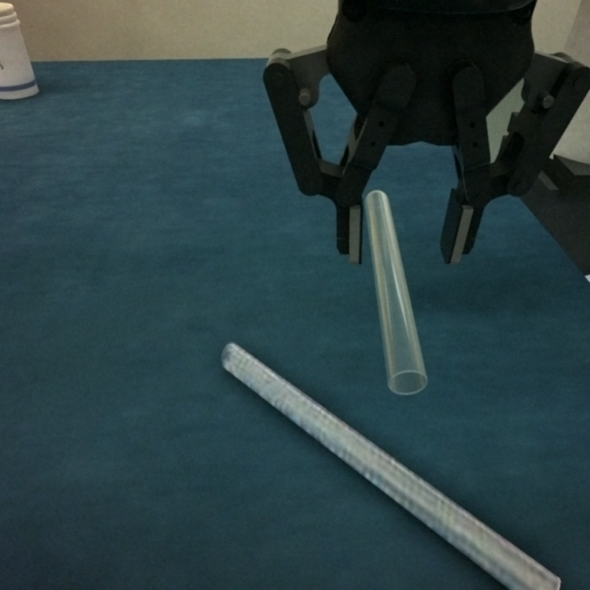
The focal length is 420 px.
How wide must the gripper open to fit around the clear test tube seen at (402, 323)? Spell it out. twenty millimetres
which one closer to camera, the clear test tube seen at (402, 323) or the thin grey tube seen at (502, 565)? the thin grey tube
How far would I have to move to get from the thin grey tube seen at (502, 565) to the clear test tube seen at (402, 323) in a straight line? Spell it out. one hundred twenty-two millimetres
